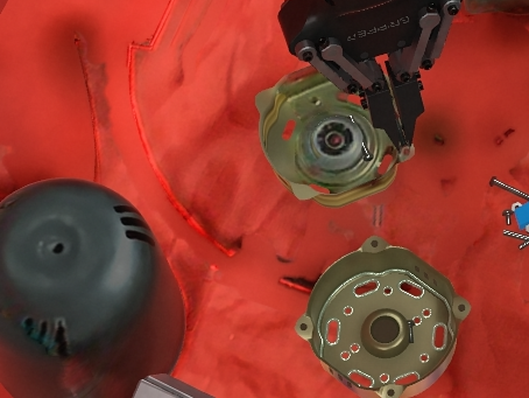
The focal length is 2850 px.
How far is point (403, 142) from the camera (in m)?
1.533
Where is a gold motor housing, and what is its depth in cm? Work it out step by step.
Location: (317, 153)
Edges: (257, 93), (380, 191)
Size in the image = √((380 − 257)² + (191 − 93)²) = 157 px
Actual size ≈ 8.7 cm
Depth = focal length × actual size ÷ size in the image = 2850 × 8.7 ÷ 157 = 157.9 cm
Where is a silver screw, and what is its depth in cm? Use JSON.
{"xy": [506, 232], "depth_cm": 155.8}
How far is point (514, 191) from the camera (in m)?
1.571
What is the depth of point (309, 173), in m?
1.587
